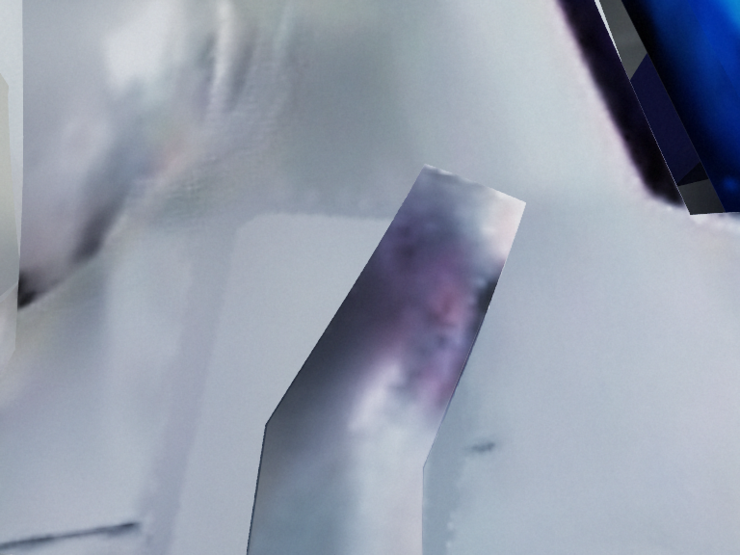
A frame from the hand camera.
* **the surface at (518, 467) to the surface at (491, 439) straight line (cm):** 1.2
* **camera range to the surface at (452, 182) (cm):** 12.7
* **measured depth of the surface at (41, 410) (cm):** 20.2
